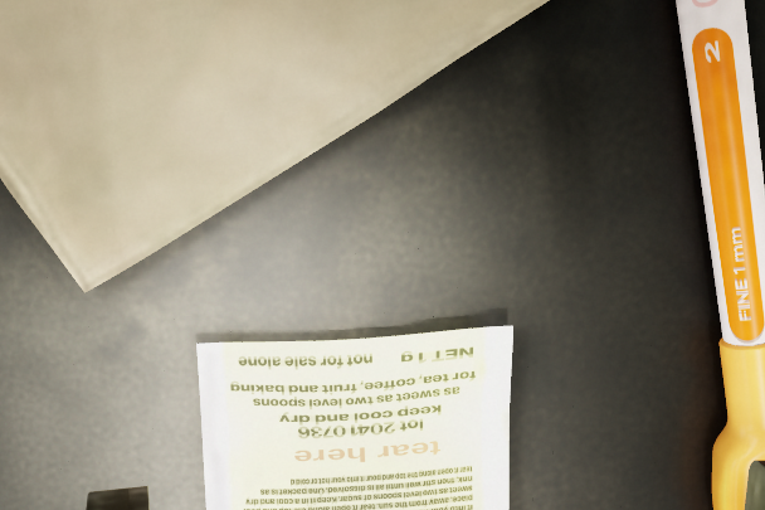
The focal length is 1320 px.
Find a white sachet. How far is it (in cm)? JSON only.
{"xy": [350, 464], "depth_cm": 23.9}
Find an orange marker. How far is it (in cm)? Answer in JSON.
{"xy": [701, 0], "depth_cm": 21.1}
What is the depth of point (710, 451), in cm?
24.5
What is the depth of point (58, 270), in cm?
23.2
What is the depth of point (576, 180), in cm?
22.9
